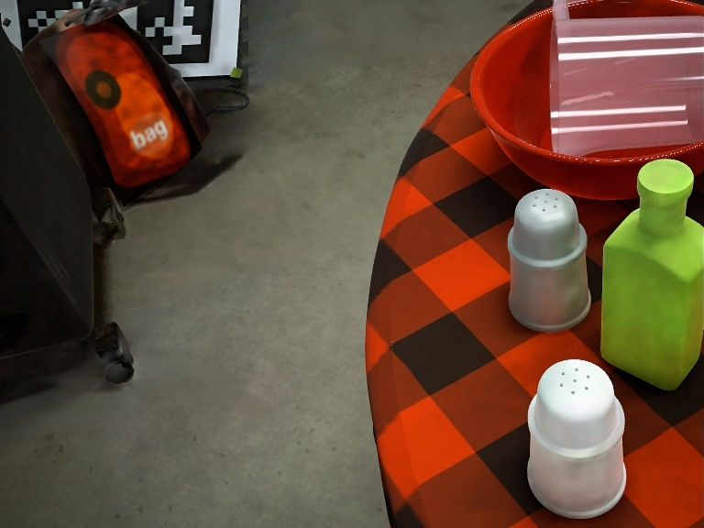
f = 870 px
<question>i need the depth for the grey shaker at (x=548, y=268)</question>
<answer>~42 centimeters</answer>
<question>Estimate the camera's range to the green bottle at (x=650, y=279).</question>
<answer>~36 centimeters</answer>
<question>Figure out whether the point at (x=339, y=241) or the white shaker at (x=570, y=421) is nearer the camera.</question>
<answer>the white shaker at (x=570, y=421)</answer>
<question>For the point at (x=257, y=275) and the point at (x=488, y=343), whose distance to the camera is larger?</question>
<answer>the point at (x=257, y=275)</answer>
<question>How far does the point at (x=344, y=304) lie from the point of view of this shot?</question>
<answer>~150 centimeters</answer>
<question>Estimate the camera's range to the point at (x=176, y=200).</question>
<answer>~179 centimeters</answer>
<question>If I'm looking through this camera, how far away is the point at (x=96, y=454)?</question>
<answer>~138 centimeters</answer>
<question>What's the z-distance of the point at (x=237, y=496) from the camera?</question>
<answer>~128 centimeters</answer>
